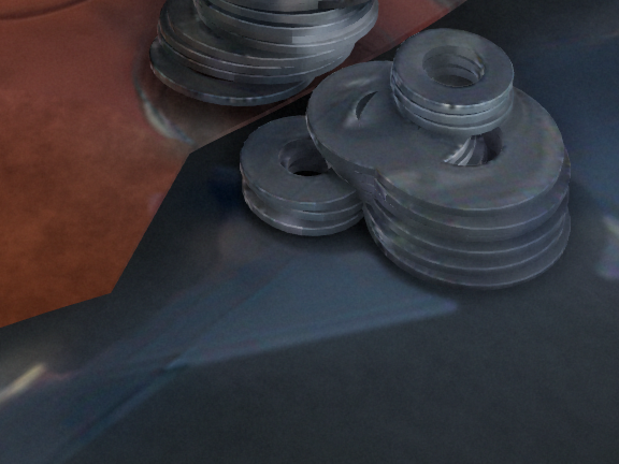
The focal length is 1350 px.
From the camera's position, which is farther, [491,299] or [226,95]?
[226,95]

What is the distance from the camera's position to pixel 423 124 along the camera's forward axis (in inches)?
9.57

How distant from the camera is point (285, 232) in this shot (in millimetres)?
243

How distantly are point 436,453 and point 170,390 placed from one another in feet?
0.143

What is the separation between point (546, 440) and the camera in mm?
209

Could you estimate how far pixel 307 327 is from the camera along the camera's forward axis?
0.741 feet

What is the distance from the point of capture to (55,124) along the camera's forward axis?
263mm

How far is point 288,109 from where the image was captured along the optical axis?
26.9 cm

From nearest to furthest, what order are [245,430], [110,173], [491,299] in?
[245,430]
[491,299]
[110,173]

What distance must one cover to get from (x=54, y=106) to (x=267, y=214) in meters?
0.054

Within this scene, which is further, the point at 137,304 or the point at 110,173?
the point at 110,173

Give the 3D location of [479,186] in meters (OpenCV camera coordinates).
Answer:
(0.030, -0.008, 0.234)

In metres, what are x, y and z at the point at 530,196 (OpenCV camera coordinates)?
(0.038, -0.006, 0.233)

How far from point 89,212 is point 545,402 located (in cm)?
8.8

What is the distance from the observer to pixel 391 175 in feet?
0.770

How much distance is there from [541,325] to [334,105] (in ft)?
0.183

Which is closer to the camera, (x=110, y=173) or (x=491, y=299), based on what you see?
(x=491, y=299)

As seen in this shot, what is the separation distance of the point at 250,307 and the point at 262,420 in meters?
0.024

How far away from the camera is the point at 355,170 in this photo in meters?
0.238

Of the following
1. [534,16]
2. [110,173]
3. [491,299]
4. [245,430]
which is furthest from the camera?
[534,16]

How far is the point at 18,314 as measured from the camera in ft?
0.741

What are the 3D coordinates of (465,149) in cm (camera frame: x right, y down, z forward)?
(2.8, -1.5, 24.3)

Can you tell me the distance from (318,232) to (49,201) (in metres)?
0.050
